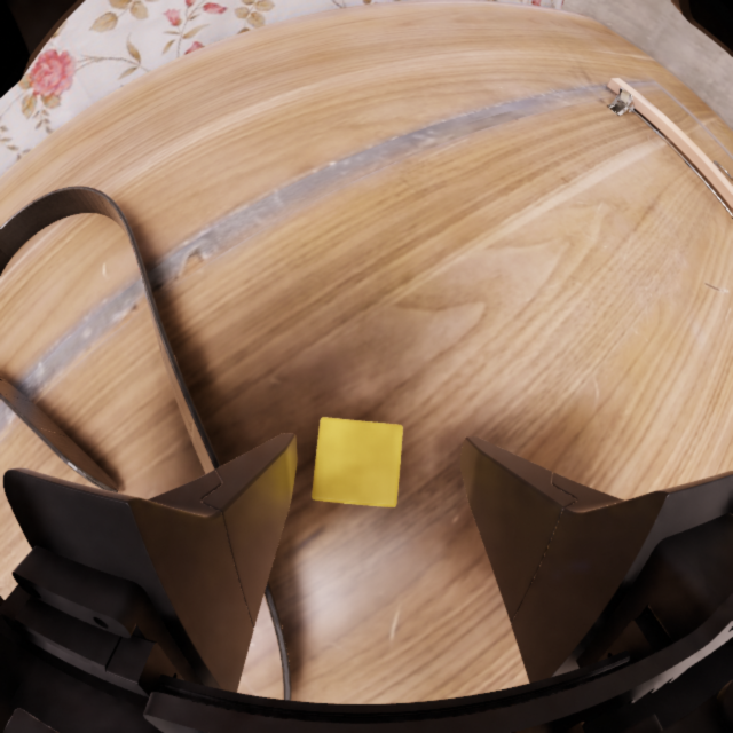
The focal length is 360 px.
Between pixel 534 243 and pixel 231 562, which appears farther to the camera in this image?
pixel 534 243

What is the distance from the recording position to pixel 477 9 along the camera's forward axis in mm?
290

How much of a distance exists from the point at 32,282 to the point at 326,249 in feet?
0.606

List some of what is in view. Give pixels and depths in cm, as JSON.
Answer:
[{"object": "wooden bar", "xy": [652, 115], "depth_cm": 21.9}, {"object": "dark belt", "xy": [80, 196], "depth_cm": 14.5}]

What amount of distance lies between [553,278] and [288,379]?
13.3 centimetres

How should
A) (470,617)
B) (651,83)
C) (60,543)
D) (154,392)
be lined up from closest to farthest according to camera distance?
1. (60,543)
2. (470,617)
3. (154,392)
4. (651,83)

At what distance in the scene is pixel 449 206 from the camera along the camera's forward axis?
0.542 feet

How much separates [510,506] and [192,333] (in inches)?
5.28

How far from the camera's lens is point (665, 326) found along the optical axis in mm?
153

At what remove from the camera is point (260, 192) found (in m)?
0.164

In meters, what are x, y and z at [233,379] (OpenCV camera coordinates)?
(-0.053, 0.005, 0.135)

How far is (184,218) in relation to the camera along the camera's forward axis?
158 millimetres

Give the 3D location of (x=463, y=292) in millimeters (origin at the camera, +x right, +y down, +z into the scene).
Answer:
(42, -32, 151)

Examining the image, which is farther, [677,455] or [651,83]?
[651,83]

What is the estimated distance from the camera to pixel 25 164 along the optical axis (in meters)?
0.181

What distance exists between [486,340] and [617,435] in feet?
0.258

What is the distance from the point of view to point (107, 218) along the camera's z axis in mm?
159

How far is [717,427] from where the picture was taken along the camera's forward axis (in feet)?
0.450
